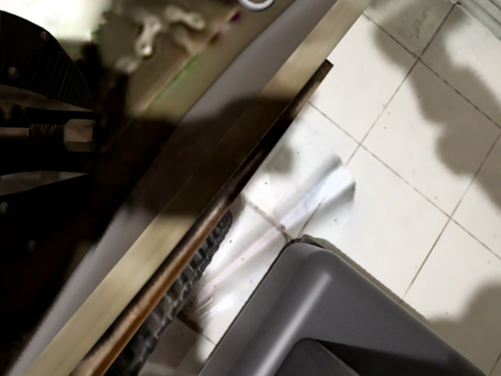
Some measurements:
Prompt: Robot, how far forward along the approach axis is the surface at (164,7) from your fingertips?
Response: about 43 mm

Prompt: Robot, how far forward along the approach axis is the surface at (231,43) from your fingertips?
Response: about 53 mm

Prompt: Robot, how far forward along the approach axis is the surface at (127,322) from your fingertips?
Response: about 22 mm

Prompt: which way to nudge the arm for the surface at (164,7), left or right
Response: right

